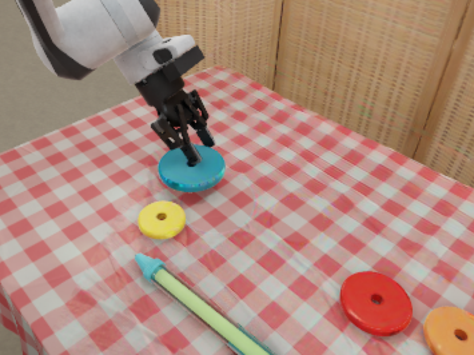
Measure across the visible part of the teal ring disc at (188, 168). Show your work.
Actual size ≈ 11.6 cm
Opposite edges: (157, 168), (225, 168)
Size in pixels = 225 - 157 = 68 px
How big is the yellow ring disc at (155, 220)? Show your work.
Actual size ≈ 7.7 cm
Opposite edges: (137, 220), (185, 220)
Size in pixels = 185 - 137 = 48 px
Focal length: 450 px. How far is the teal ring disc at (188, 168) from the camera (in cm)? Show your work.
Distance from the camera = focal length * actual size / size in pixels = 450 * 11.6 / 68 = 76.8 cm
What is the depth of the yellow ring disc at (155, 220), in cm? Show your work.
Distance from the camera = focal length * actual size / size in pixels = 450 * 7.7 / 48 = 72.2 cm
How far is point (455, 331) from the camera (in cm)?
60.3
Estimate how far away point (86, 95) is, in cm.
241.0
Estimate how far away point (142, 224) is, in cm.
72.6
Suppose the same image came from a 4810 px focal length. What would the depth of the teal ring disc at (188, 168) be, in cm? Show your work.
Distance from the camera = focal length * actual size / size in pixels = 4810 * 11.6 / 68 = 820.5 cm
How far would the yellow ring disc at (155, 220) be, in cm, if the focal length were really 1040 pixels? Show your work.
Distance from the camera = focal length * actual size / size in pixels = 1040 * 7.7 / 48 = 166.8 cm
